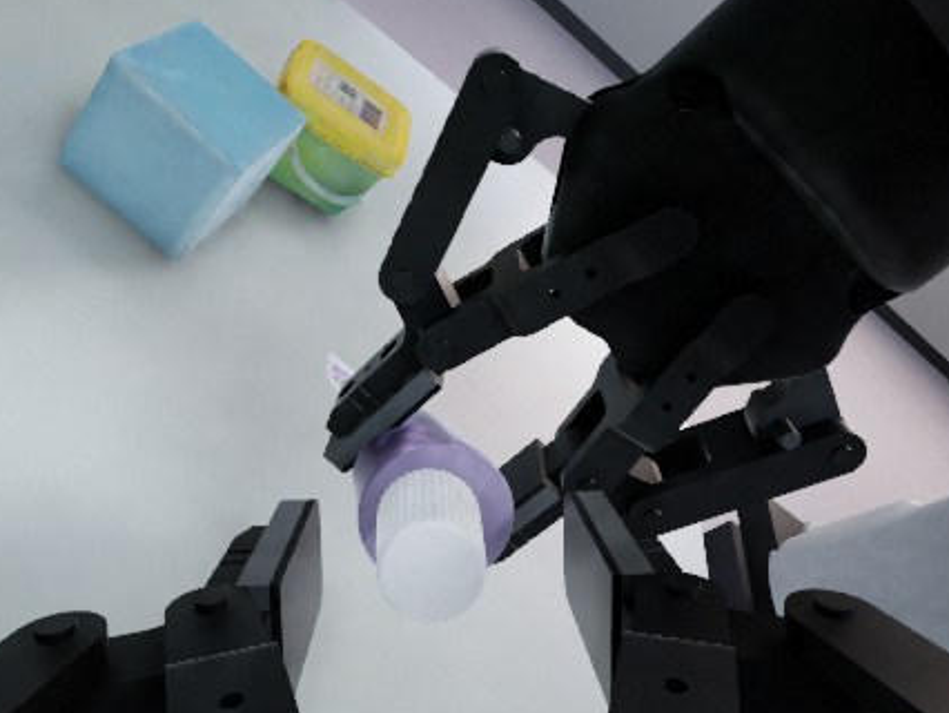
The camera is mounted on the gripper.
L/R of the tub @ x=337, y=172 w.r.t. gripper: left
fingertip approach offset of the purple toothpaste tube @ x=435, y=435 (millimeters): 37
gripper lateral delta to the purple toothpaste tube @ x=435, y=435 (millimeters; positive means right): -1
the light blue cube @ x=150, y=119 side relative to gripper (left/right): left
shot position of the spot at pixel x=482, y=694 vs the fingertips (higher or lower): lower
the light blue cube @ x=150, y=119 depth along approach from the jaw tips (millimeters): 202
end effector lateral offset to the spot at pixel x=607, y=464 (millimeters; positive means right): 41
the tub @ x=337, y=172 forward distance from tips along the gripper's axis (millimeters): 311
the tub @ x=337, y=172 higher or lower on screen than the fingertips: higher
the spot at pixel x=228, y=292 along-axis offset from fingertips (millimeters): 242
